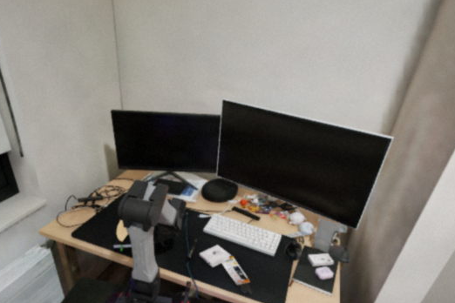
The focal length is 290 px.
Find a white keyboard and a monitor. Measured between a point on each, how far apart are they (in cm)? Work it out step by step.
White keyboard: pixel (248, 235), depth ≈ 125.6 cm
Monitor: pixel (279, 157), depth ≈ 129.6 cm
Gap across the image ≈ 36.8 cm
Depth gap = 129.6 - 125.6 = 4.0 cm
Straight-line distance = √(gap across the image² + depth gap²) = √(36.8² + 4.0²) = 37.0 cm
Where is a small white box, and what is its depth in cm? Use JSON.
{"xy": [315, 261], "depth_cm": 115.1}
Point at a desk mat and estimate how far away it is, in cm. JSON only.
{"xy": [174, 257], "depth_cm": 115.8}
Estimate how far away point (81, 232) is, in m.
1.25
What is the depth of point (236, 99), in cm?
156.6
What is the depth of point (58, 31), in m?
1.28
